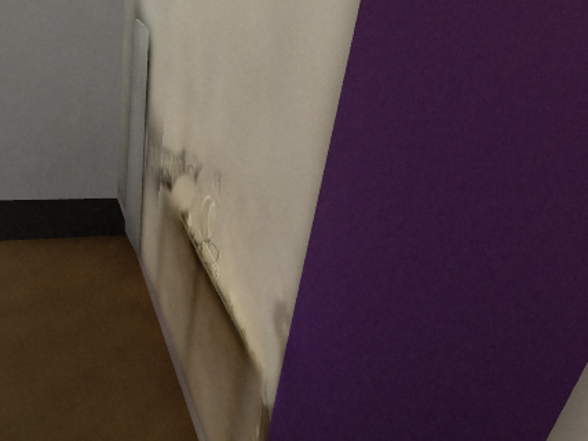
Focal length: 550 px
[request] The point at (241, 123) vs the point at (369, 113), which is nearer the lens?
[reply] point at (369, 113)
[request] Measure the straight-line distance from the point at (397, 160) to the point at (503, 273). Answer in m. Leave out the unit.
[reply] 0.39
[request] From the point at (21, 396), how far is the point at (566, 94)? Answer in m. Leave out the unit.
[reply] 3.09
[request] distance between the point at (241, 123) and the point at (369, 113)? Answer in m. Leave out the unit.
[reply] 0.91
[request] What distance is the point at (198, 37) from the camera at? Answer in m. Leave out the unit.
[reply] 2.67
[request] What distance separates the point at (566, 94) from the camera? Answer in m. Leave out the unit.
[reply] 0.88
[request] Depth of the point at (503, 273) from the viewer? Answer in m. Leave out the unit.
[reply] 1.01
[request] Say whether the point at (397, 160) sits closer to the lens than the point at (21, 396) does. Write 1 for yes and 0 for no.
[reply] 1
